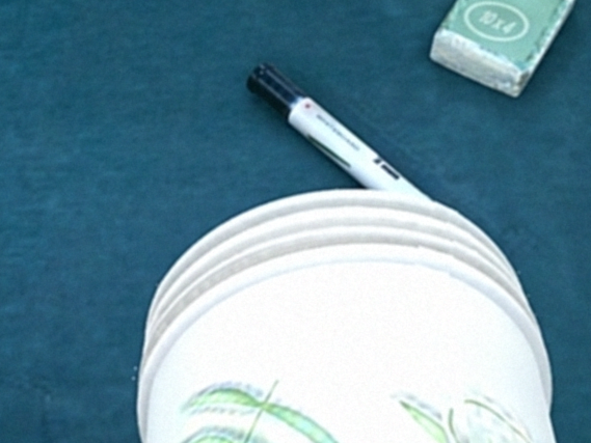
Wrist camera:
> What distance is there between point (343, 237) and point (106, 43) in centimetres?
That's roughly 38.2 cm.
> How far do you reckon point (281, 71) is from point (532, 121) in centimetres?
Straight line: 13.3 cm.
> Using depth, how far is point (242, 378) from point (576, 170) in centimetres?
I get 36.4 cm.
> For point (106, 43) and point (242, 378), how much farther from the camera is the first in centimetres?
Around 36.8 cm deeper.
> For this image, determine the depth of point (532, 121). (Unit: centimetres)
Looks like 46.0 cm.
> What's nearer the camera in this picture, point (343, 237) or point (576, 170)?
Point (343, 237), I think.
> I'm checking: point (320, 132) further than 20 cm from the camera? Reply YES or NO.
YES.
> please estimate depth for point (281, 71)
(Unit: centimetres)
It's roughly 47.4 cm from the lens.
